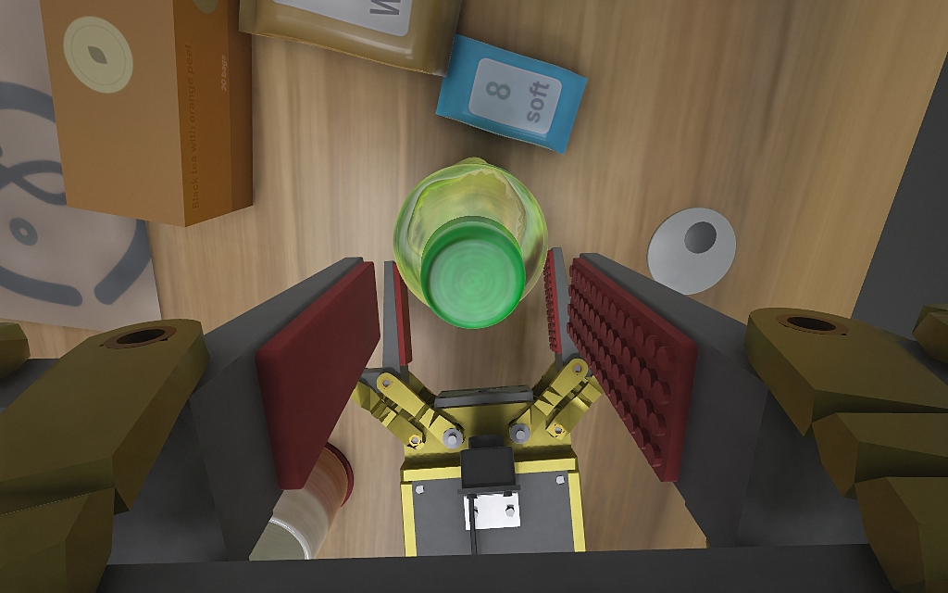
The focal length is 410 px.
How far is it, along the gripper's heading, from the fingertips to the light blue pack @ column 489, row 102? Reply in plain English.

The along-axis distance from the fingertips to the light blue pack @ column 489, row 102 works out to 18.5 cm.

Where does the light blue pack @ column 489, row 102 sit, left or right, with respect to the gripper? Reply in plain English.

The side of the gripper that the light blue pack @ column 489, row 102 is on is the right.

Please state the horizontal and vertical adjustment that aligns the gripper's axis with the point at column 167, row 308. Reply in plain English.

The horizontal and vertical correction to target the point at column 167, row 308 is 23.6 cm to the left and 7.0 cm down.

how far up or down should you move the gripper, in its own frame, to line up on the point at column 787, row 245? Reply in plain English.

For the arm to point straight at the point at column 787, row 245, its up/down shift in the gripper frame is 2.2 cm down.

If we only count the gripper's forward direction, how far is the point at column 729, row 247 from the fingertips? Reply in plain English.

For the fingertips to be even with the point at column 729, row 247, the arm must advance 20.3 cm.

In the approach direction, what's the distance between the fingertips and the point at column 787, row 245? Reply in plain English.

Along the gripper's pointing direction, the point at column 787, row 245 lies ahead of the fingertips by 20.5 cm.

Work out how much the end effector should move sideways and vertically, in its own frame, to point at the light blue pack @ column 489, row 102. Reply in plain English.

The sideways and vertical offset from the gripper's axis to the light blue pack @ column 489, row 102 is 1.4 cm to the right and 7.5 cm up.

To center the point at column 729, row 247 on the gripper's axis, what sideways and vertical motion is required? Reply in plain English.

In gripper coordinates, pointing the fingers straight at the point at column 729, row 247 calls for a shift of 19.9 cm to the right and 2.3 cm down.

